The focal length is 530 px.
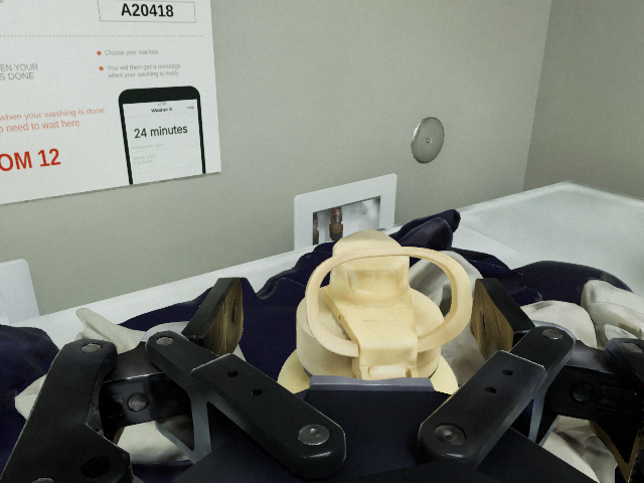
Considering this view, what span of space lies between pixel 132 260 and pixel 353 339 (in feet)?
2.44

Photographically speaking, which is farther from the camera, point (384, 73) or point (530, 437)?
point (384, 73)

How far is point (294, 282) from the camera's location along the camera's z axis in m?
0.65

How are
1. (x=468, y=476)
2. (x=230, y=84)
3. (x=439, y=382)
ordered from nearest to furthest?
(x=468, y=476), (x=439, y=382), (x=230, y=84)

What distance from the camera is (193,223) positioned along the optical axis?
92.6cm

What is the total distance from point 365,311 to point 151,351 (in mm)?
113

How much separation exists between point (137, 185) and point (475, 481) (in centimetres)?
84.9

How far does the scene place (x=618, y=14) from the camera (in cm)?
120.1

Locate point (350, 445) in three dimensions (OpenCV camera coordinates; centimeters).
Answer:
(0.6, 4.1, 10.7)

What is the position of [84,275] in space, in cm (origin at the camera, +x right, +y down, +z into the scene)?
(-37.9, 5.4, 84.0)

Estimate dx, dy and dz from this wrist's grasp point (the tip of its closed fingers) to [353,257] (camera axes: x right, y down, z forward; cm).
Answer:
(0.0, -1.0, 0.9)

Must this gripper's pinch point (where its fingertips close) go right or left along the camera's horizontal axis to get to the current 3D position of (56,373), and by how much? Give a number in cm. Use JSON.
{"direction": "left", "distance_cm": 7.6}

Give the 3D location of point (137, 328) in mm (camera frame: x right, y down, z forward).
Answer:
(-202, 95, 576)

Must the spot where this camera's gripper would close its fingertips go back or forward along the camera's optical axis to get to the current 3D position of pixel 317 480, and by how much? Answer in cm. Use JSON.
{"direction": "back", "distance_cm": 10.3}

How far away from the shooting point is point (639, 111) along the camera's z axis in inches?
47.58

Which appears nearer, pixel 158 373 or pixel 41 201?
pixel 158 373

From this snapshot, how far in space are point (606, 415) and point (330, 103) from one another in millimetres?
934

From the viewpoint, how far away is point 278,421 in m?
0.10

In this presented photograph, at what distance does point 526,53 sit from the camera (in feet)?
4.35

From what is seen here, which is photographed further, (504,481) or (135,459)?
(135,459)

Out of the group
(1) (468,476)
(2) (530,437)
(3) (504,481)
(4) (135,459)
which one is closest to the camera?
(1) (468,476)

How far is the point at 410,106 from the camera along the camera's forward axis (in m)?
1.14

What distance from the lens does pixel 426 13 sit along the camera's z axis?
1090 mm

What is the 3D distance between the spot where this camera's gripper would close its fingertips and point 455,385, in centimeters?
8.9

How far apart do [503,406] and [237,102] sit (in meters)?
0.86

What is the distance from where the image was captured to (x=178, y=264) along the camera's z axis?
0.93m

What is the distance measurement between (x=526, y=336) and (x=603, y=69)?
1.34 meters
